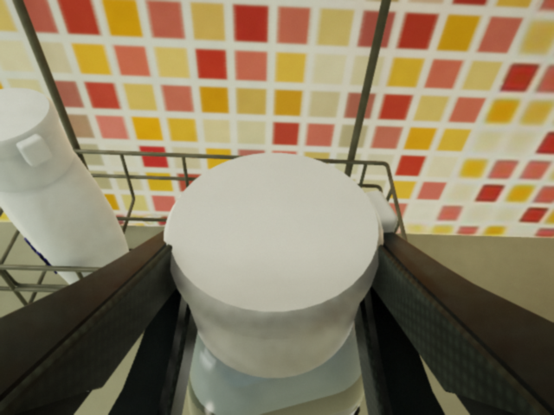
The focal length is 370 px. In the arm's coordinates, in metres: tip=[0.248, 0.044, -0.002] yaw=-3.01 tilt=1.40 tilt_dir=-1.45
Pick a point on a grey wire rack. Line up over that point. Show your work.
Grey wire rack: at (27, 26)
Spot straight below the gripper: (268, 350)
Gap right in the picture ≈ -0.140 m
Gap up in the picture ≈ 0.167 m
Picture right, in the arm's axes = (cos(yaw), sin(yaw)) = (cos(-3.01), sin(-3.01)) = (-0.991, -0.131)
Picture up, in the arm's axes = (-sin(yaw), cos(yaw)) = (0.131, -0.991)
Move = gap right × picture right + gap up × picture up = -0.140 × (-0.991, -0.131) + 0.167 × (0.131, -0.991) = (0.161, -0.147) m
Goal = tip + move = (0.248, 0.044) + (0.161, -0.147) = (0.409, -0.103) m
Length of the move = √(0.161² + (-0.147)²) = 0.218 m
Lined up before moving (within 0.02 m)? 0.218 ≥ 0.02, so no
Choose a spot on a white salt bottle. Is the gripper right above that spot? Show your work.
White salt bottle: at (74, 228)
Spot straight below the gripper: (268, 350)
Gap right in the picture ≈ -0.105 m
Gap up in the picture ≈ 0.080 m
Picture right, in the arm's axes = (cos(yaw), sin(yaw)) = (cos(-3.01), sin(-3.01)) = (-0.991, -0.131)
Picture up, in the arm's axes = (-sin(yaw), cos(yaw)) = (0.131, -0.991)
Move = gap right × picture right + gap up × picture up = -0.105 × (-0.991, -0.131) + 0.080 × (0.131, -0.991) = (0.115, -0.066) m
Goal = tip + move = (0.248, 0.044) + (0.115, -0.066) = (0.363, -0.022) m
Length of the move = √(0.115² + (-0.066)²) = 0.133 m
Lined up (within 0.02 m)? 0.133 ≥ 0.02, so no
